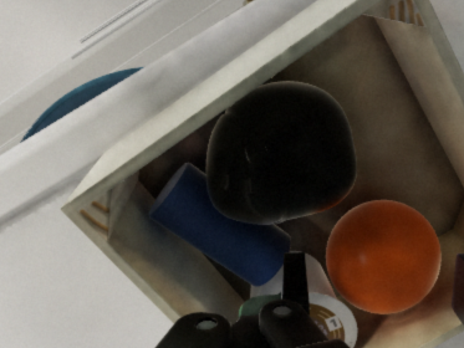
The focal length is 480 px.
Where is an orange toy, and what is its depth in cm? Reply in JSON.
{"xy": [362, 249], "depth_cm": 19.0}
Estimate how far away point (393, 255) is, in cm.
18.6
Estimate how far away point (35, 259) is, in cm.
23.0
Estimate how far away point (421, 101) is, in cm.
20.5
